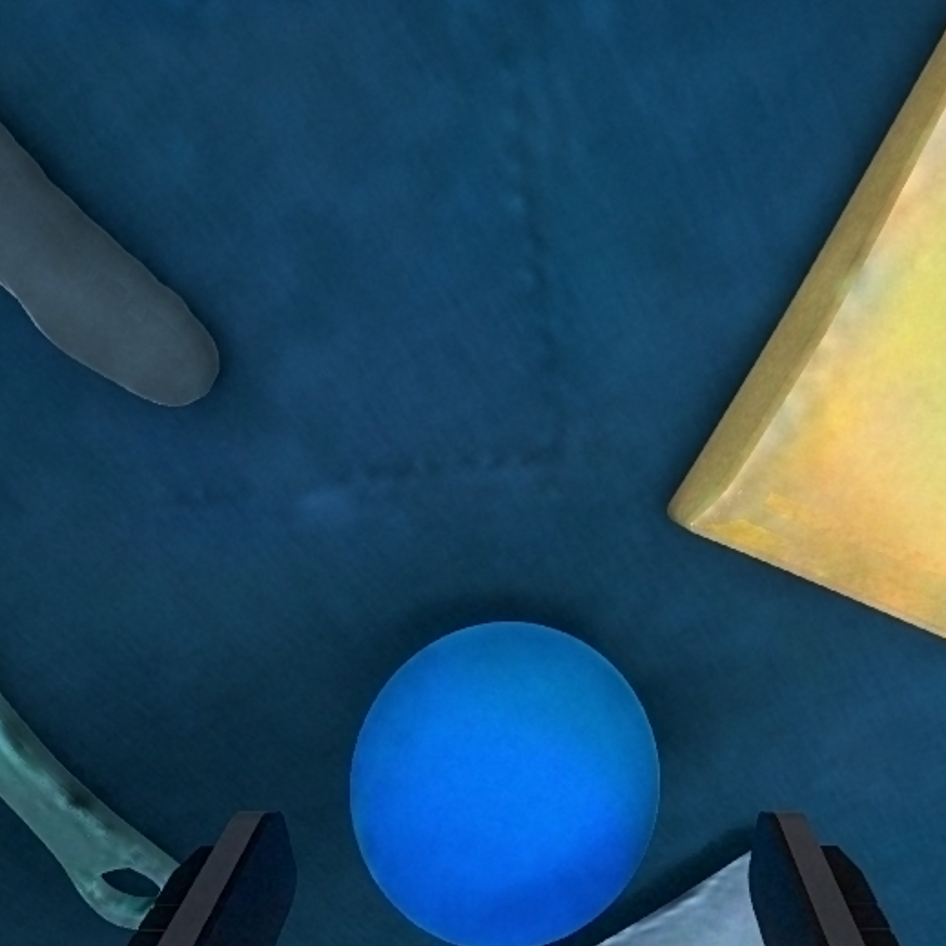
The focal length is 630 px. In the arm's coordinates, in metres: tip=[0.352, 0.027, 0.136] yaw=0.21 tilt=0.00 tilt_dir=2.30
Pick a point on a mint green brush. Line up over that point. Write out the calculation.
Mint green brush: pixel (66, 828)
Spot straight below the gripper: (531, 682)
Offset right in the image ~ -0.129 m
Offset up in the image ~ -0.044 m
Image right, in the arm's axes = (cos(yaw), sin(yaw)) = (cos(0.21), sin(0.21)) = (0.978, 0.208)
Image up, in the arm's axes = (-sin(yaw), cos(yaw)) = (-0.208, 0.978)
Move = offset right * image right + offset up * image up = -0.129 * (0.978, 0.208) + (-0.044) * (-0.208, 0.978) = (-0.117, -0.070) m
Goal = tip + move = (0.352, 0.027) + (-0.117, -0.070) = (0.235, -0.043) m
Length of the move = sqrt((-0.117)**2 + (-0.070)**2) = 0.136 m
Lined up before the move (within 0.02 m)? 0.136 >= 0.02, so no
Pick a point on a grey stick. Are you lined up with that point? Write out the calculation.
Grey stick: pixel (181, 354)
Spot straight below the gripper: (531, 682)
Offset right in the image ~ -0.062 m
Offset up in the image ~ 0.083 m
Image right, in the arm's axes = (cos(yaw), sin(yaw)) = (cos(0.21), sin(0.21)) = (0.978, 0.208)
Image up, in the arm's axes = (-sin(yaw), cos(yaw)) = (-0.208, 0.978)
Move = offset right * image right + offset up * image up = -0.062 * (0.978, 0.208) + 0.083 * (-0.208, 0.978) = (-0.078, 0.068) m
Goal = tip + move = (0.352, 0.027) + (-0.078, 0.068) = (0.274, 0.095) m
Length of the move = sqrt((-0.078)**2 + 0.068**2) = 0.103 m
Lined up (within 0.02 m)? 0.103 >= 0.02, so no
